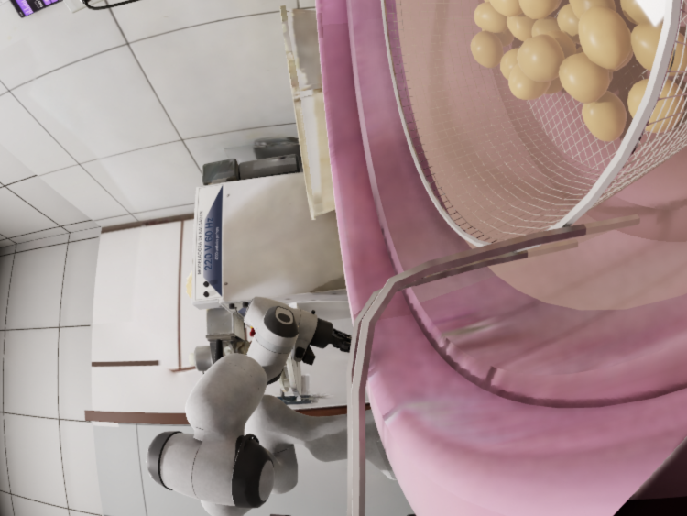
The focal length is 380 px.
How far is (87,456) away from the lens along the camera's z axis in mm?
1352

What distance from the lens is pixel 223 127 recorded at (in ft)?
4.045

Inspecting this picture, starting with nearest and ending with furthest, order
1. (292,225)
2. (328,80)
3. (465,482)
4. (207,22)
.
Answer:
1. (465,482)
2. (328,80)
3. (207,22)
4. (292,225)

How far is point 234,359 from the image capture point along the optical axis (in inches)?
24.69

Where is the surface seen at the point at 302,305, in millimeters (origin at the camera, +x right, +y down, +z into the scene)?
(-125, 146, 1153)

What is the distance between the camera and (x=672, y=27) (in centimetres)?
4.1

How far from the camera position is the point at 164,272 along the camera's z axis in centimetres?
166.6

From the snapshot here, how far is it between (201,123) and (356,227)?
3.840ft

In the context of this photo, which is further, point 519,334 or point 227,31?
point 227,31

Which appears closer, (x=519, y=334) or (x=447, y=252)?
(x=519, y=334)

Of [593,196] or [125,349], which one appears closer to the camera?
[593,196]

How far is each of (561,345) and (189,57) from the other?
1.131 m

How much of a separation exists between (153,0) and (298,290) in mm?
873

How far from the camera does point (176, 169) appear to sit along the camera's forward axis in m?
1.411

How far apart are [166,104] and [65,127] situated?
1.324ft

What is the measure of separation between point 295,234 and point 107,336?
3.850 ft

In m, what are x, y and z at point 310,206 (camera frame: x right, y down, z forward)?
(-0.087, -0.134, 0.980)

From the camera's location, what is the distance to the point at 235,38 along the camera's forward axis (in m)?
0.883

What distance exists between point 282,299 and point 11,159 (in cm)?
127.7

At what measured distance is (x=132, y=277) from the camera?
1656 millimetres

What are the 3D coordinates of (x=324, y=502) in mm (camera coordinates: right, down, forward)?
(-75, 995, 1325)

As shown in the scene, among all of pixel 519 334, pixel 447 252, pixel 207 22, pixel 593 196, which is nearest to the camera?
pixel 593 196

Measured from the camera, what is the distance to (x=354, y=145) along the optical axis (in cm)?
26.4
